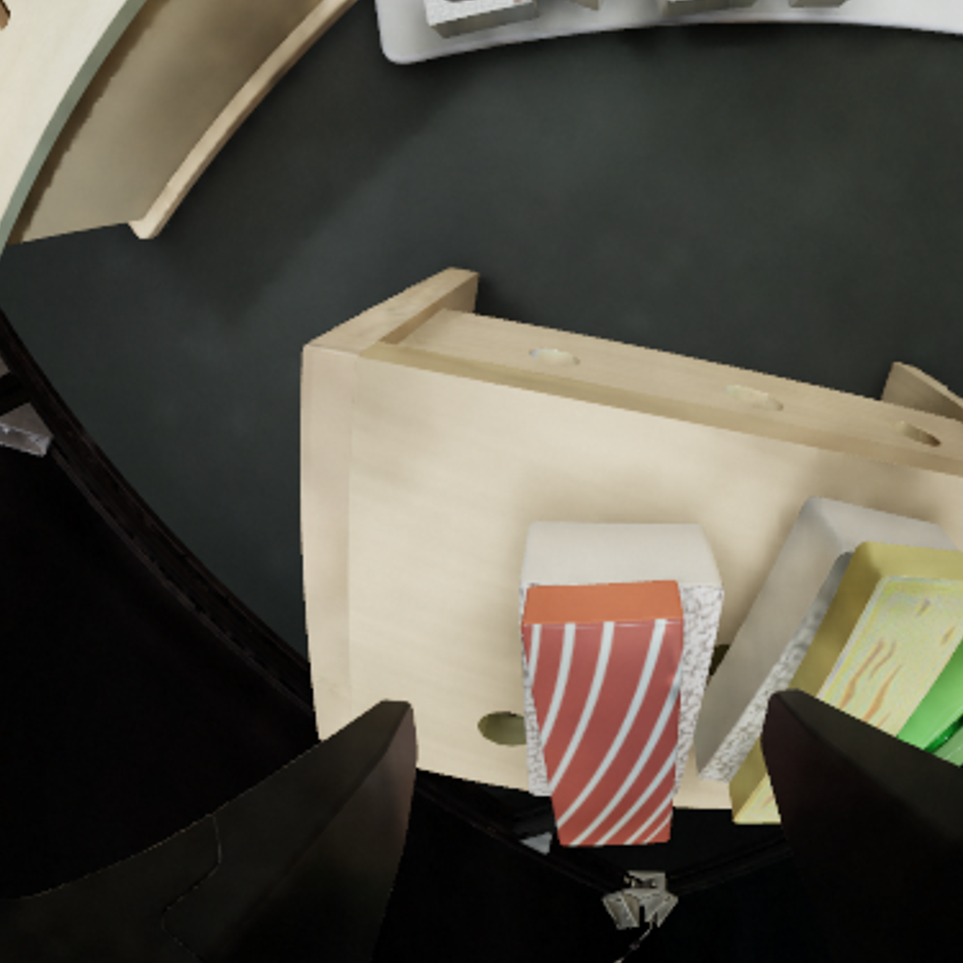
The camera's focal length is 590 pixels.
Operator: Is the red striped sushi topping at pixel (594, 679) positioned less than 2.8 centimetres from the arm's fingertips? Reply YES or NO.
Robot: YES
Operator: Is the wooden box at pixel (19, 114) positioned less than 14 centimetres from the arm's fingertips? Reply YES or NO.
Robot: NO
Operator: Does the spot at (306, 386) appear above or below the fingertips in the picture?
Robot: above
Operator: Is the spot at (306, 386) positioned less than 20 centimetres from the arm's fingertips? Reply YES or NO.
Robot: YES
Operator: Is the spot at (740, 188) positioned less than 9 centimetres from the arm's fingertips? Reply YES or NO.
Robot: NO
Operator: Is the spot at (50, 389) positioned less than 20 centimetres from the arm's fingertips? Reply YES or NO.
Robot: NO
